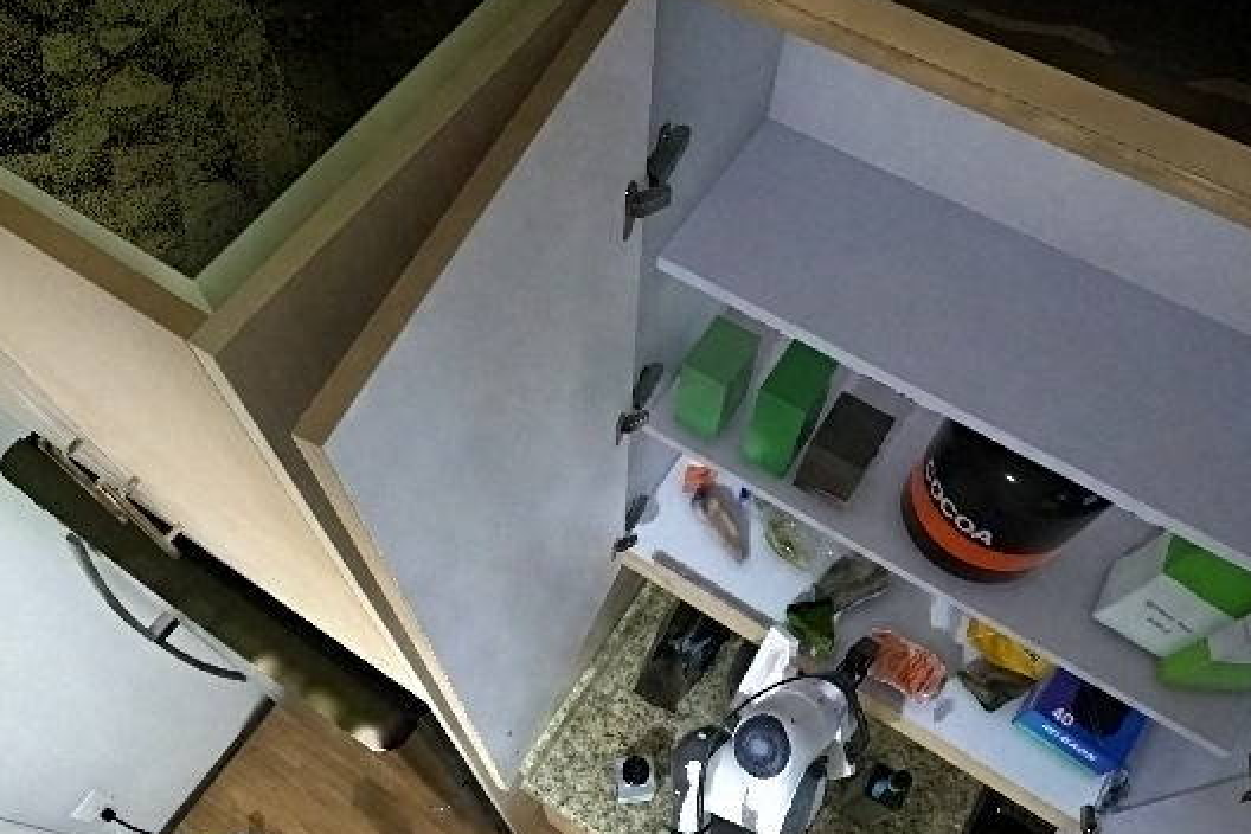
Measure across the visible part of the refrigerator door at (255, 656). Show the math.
Real span ~ 84.0 cm
Endpoints: (0, 473), (454, 799)
Apparent span = sqrt((454 - 0)**2 + (799 - 473)**2) = 559 px
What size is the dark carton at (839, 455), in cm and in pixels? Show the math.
Real span ~ 13.2 cm
Endpoints: (816, 497), (867, 405)
Apparent span = sqrt((867 - 816)**2 + (497 - 405)**2) = 105 px
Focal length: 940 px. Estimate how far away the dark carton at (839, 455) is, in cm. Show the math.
Depth = focal length * real span / apparent span = 940 * 13.2 / 105 = 118.2 cm
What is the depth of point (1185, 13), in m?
0.545
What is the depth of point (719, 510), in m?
1.495
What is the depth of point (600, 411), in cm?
97.4
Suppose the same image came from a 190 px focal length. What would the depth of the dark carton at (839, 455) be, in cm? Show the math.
Depth = focal length * real span / apparent span = 190 * 13.2 / 105 = 23.9 cm
